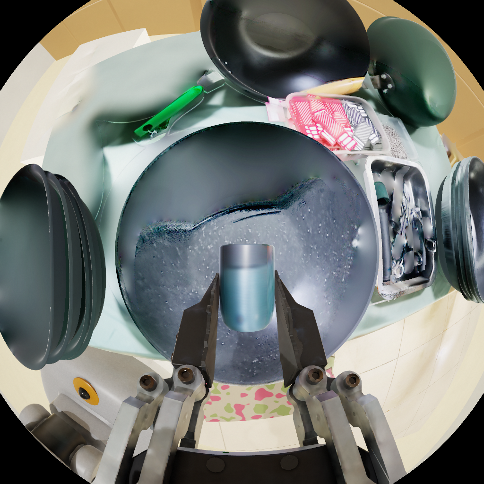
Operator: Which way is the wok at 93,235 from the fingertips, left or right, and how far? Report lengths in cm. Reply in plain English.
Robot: The side offset from the fingertips to the wok at 93,235 works out to 21.6 centimeters left.
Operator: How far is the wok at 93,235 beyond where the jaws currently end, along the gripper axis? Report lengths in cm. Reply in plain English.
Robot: Looking down the gripper's axis, the fingertips are behind the wok at 93,235 by 11.1 centimeters.
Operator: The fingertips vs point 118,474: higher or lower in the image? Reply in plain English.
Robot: In the image, the fingertips appear higher than point 118,474.
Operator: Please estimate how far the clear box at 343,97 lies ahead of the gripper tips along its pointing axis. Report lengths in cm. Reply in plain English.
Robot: Only counting the approach direction, the clear box at 343,97 is forward of the fingertip plane by 28.2 centimeters.
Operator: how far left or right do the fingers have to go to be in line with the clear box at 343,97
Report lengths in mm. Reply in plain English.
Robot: The arm's lateral step to align the jaws with the clear box at 343,97 is 189 millimeters right.
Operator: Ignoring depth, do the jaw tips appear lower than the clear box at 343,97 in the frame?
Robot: Yes.
